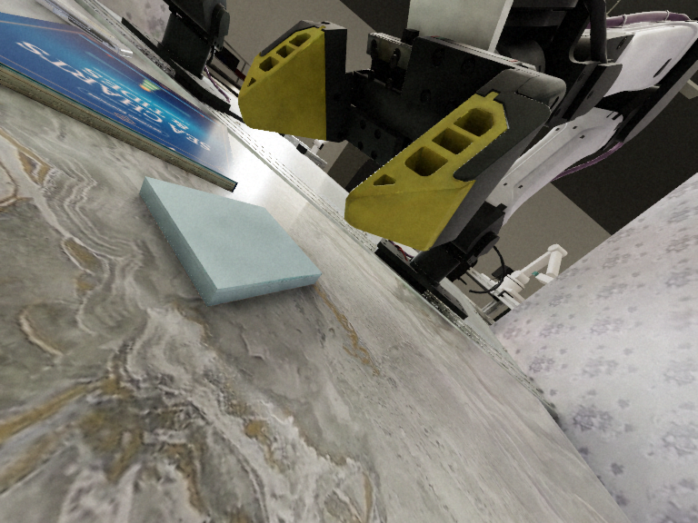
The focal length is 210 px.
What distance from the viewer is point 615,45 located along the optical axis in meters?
0.156

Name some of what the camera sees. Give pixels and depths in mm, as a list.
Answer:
- blue book (28, 53): 118 mm
- light blue square block (254, 248): 116 mm

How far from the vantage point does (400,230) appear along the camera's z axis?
8.0 cm

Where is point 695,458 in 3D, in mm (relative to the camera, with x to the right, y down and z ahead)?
(379, 216, 226)

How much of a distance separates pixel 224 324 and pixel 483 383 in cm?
26.2

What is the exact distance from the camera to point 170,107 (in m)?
0.205

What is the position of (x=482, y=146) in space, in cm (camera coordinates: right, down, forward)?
(4.3, -3.7, 6.6)

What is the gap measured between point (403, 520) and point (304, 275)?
10.9cm

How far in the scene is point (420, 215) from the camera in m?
0.073

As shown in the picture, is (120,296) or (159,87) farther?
(159,87)

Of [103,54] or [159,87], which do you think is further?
[159,87]

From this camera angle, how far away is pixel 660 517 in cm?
21.9

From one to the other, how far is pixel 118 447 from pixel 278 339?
0.053m

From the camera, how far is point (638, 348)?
1.059 feet

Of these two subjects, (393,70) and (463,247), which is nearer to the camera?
(393,70)

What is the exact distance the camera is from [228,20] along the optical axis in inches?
14.50

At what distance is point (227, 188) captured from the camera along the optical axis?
17.3 centimetres

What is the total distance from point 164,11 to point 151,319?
94.0 cm
